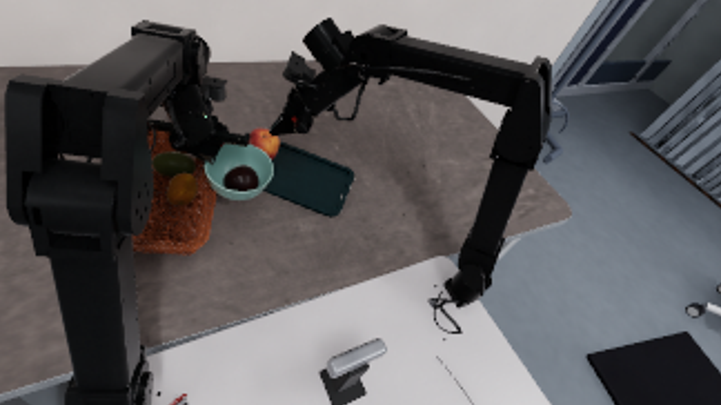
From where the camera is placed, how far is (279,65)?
1.17 metres

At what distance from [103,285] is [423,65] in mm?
464

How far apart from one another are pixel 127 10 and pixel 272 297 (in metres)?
0.79

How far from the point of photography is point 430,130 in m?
1.16

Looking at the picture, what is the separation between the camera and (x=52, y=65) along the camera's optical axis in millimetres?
900

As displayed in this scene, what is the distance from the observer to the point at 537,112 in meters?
0.48

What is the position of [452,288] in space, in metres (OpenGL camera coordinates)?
(0.179, -0.165, -0.778)

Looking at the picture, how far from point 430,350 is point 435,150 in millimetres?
578

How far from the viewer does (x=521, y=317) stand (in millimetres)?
1757

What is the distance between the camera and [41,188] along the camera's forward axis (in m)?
0.27

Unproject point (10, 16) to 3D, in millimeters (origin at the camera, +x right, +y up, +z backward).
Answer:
(-789, 419, -790)

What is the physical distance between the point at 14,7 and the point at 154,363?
843 mm

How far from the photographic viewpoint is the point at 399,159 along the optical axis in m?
1.04

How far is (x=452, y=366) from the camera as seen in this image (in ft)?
2.32

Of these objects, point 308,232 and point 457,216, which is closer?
point 308,232

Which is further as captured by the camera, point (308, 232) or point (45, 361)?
point (308, 232)

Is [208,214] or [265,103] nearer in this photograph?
[208,214]
